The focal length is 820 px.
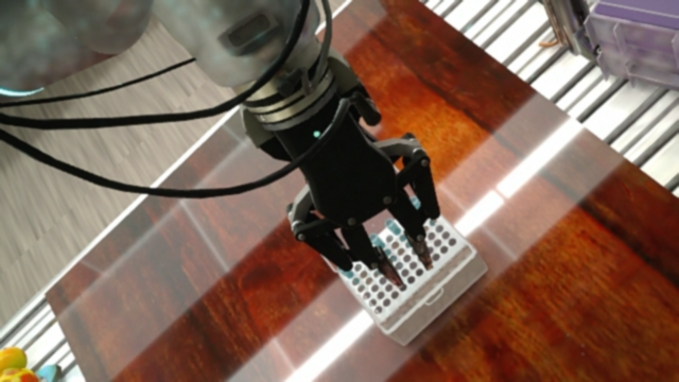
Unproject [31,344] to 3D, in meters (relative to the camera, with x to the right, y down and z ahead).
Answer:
(-0.405, 0.201, 1.080)

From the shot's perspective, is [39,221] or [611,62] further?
[39,221]

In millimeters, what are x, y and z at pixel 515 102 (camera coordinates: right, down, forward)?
(190, -96, 889)

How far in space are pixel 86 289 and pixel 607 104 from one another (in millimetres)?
677

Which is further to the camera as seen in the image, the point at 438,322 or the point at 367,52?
the point at 367,52

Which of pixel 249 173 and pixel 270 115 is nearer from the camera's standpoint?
pixel 270 115

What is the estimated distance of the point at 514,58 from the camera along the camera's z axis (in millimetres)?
932

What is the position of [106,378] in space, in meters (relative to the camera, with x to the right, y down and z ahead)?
(-0.277, 0.223, 0.977)

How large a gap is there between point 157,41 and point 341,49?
1.610 meters

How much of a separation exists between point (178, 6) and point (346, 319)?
44.4 cm

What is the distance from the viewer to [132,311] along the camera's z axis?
1008mm

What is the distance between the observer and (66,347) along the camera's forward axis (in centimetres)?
103.3

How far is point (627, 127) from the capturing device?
2.713 ft

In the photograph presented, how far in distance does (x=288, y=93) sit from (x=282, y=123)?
0.154ft

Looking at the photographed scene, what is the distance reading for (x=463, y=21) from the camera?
97.9cm

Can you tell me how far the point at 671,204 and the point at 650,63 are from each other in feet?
0.450

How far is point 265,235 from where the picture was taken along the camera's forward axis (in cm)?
96.6

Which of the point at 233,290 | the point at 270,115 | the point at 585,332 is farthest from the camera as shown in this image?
the point at 233,290

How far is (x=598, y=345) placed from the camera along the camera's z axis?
0.727 metres

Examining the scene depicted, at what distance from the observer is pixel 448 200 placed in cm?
87.1

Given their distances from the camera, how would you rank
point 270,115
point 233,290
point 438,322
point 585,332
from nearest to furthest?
point 270,115 → point 585,332 → point 438,322 → point 233,290

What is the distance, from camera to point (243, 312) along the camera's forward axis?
0.928 m

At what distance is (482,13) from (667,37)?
0.950 feet
